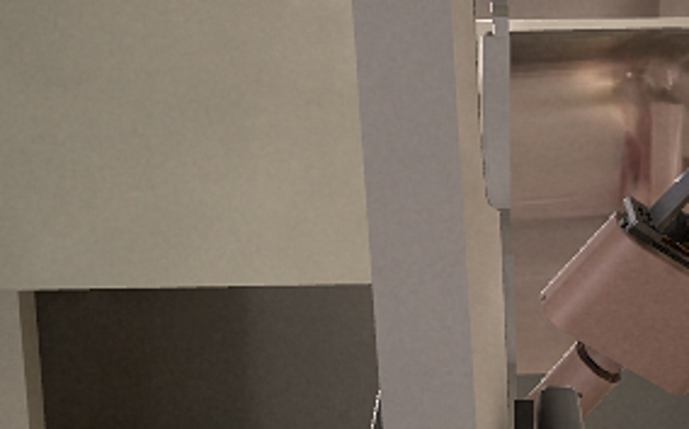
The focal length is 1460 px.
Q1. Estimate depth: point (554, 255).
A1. 2.09 metres

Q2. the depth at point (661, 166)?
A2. 2.04 metres

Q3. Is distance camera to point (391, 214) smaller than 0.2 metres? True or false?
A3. true

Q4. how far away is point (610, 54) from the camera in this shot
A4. 2.06 metres

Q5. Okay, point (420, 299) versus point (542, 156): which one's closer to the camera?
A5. point (420, 299)

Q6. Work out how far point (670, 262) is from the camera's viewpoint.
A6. 1.11 metres

